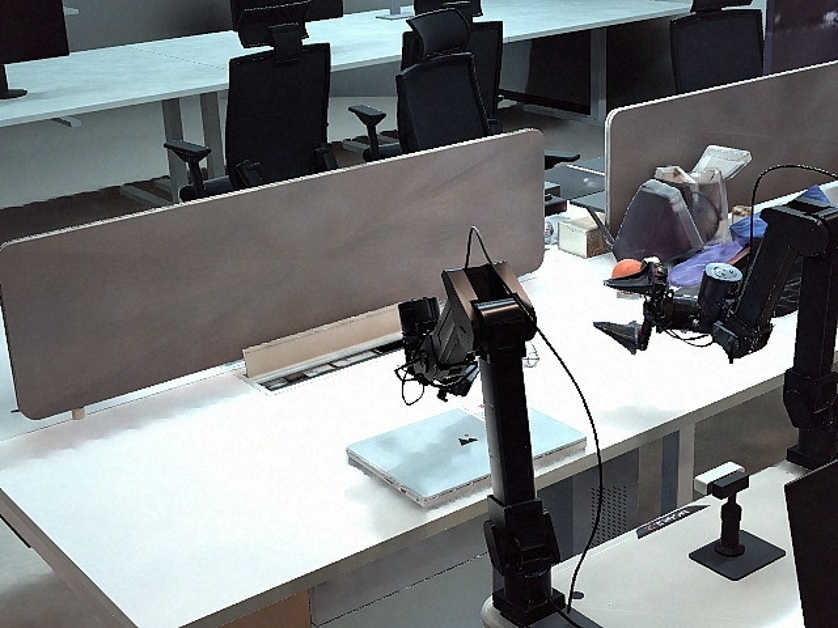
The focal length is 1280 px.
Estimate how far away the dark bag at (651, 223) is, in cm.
290.6
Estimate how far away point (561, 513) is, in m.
2.607
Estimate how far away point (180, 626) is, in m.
1.642
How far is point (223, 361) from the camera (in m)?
2.404
